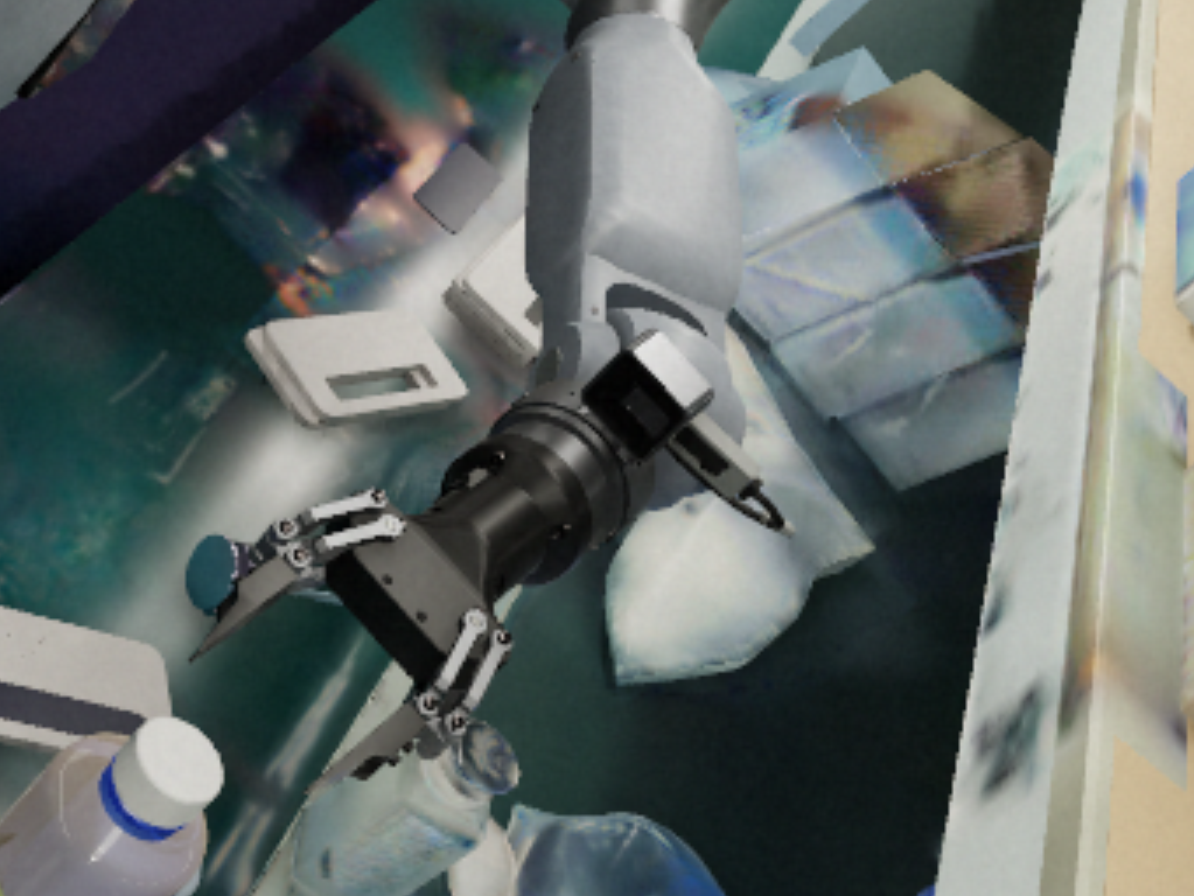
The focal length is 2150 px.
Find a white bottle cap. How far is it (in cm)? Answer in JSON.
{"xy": [169, 757], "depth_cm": 75.9}
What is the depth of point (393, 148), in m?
1.69
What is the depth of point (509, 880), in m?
1.19
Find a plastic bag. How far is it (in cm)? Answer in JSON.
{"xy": [614, 876], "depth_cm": 114.0}
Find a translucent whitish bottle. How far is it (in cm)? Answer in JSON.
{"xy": [397, 831], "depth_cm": 105.5}
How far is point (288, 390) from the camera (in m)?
1.37
